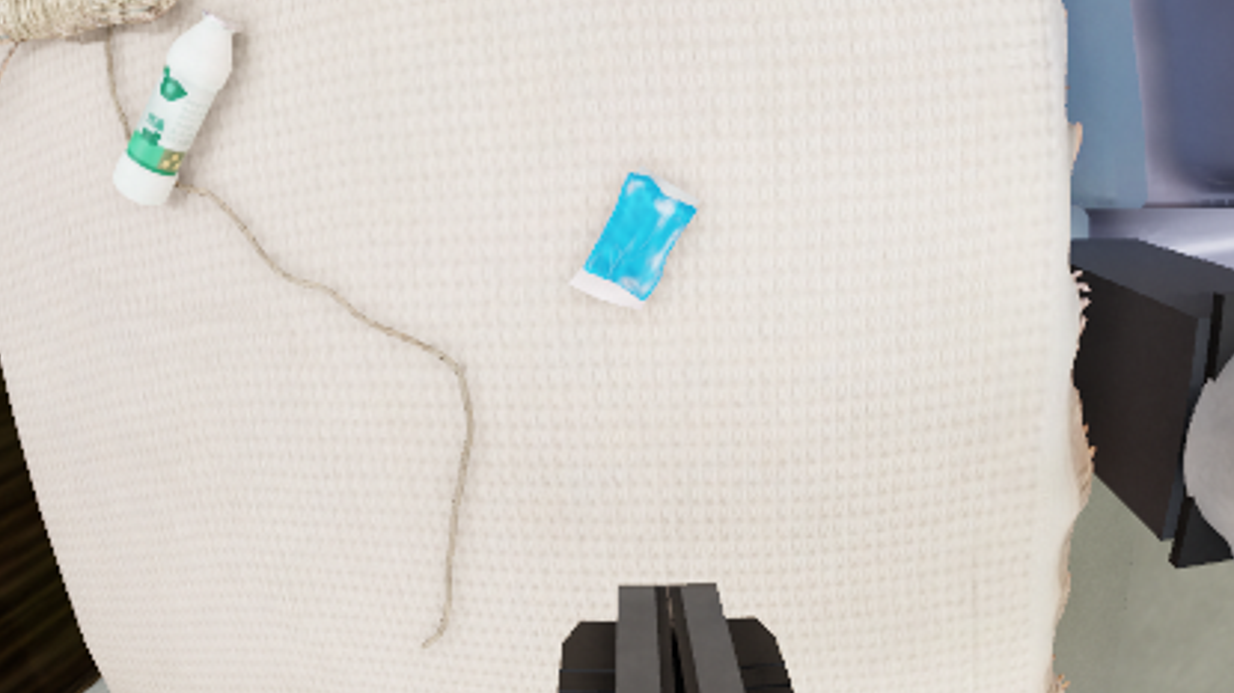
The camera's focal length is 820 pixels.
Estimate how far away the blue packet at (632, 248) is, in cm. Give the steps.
Physical size ≈ 6.6 cm
Edge pixels: (606, 299), (668, 181)
Size in pixels = √((668 - 606)² + (299 - 181)²) = 133 px
Distance = focal length × physical size / size in pixels = 820 × 6.6 / 133 = 40.7 cm
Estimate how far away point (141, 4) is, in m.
0.395
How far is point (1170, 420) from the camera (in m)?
0.404
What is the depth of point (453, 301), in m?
0.431
